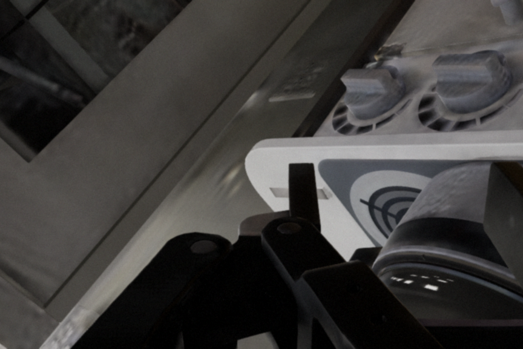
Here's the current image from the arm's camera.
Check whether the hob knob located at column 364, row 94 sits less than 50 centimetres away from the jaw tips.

Yep.

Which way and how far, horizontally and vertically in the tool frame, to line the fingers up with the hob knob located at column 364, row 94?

Right: 2.0 centimetres, down: 2.5 centimetres.

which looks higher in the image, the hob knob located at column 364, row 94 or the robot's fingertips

The hob knob located at column 364, row 94.

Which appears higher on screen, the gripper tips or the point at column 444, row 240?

The gripper tips.

